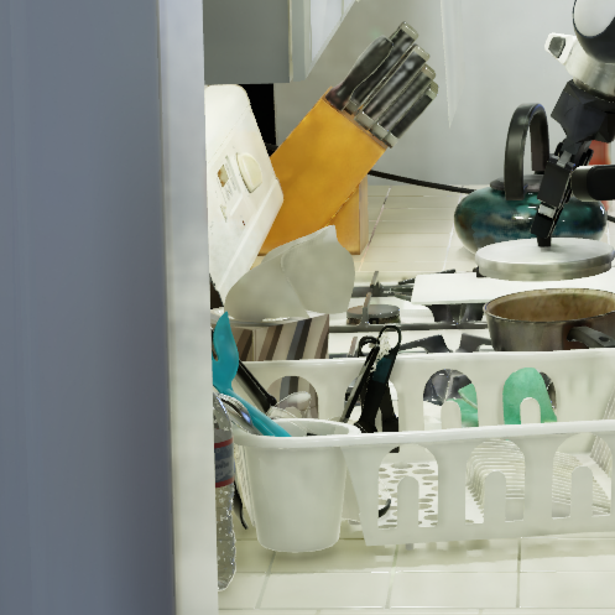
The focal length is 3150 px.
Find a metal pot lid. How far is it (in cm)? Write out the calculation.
Location: (562, 261)
Edges: (475, 261), (614, 251)
Size in the image = sqrt((614 - 475)^2 + (261 - 251)^2) = 139 px
Real size: about 15.4 cm
Distance = focal length * real size / size in the image = 3150 * 15.4 / 139 = 349.0 cm
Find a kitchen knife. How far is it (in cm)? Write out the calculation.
Location: (401, 124)
Edges: (386, 144), (433, 90)
Size in the image = sqrt((433 - 386)^2 + (144 - 90)^2) = 72 px
Real size: about 9.9 cm
Distance = focal length * real size / size in the image = 3150 * 9.9 / 72 = 433.1 cm
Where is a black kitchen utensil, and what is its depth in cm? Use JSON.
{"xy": [376, 370], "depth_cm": 310.4}
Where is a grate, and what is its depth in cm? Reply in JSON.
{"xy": [394, 291], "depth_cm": 397.3}
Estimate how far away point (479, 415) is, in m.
3.127
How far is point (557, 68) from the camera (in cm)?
485.2
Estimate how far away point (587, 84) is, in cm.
338.8
